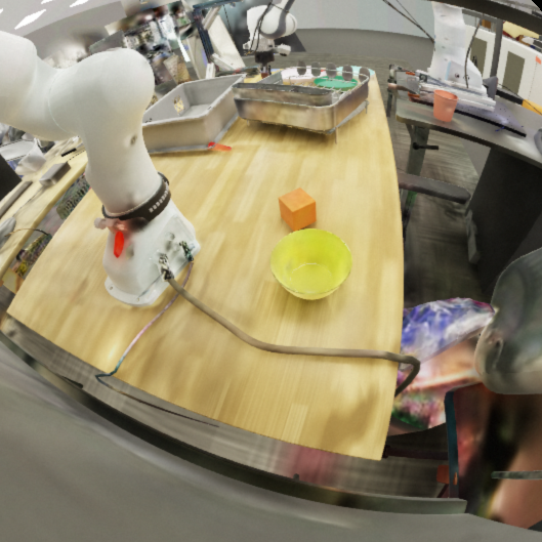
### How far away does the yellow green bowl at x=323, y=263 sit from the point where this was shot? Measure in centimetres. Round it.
About 47 centimeters from the camera.

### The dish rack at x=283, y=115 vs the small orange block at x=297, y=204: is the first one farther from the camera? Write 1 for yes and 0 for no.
1

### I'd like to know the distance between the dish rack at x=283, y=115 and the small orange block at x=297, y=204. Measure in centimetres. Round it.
Around 33 centimeters, point to point.

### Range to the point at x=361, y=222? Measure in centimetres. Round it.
Somewhere near 52 centimeters.

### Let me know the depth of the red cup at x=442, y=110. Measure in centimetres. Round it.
I'd say 62 centimeters.

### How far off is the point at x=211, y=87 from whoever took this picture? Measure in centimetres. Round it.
Maybe 91 centimeters.

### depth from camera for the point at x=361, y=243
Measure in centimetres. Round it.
The depth is 49 centimeters.

